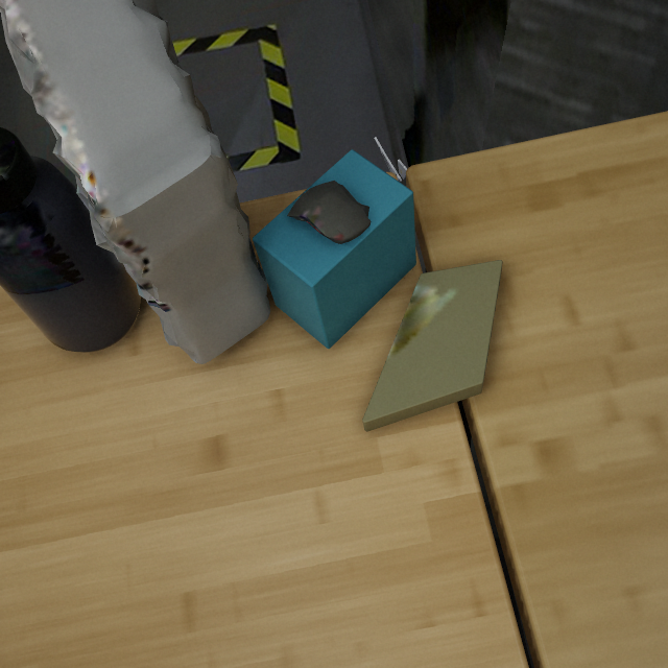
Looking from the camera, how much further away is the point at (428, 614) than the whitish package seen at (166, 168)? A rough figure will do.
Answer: 10 cm.
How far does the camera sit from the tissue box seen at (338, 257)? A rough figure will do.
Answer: Roughly 55 cm from the viewpoint.
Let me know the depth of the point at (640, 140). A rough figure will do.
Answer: Approximately 69 cm.
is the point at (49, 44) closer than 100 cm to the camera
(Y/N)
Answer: Y.
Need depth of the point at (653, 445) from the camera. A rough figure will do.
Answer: It's about 57 cm away.
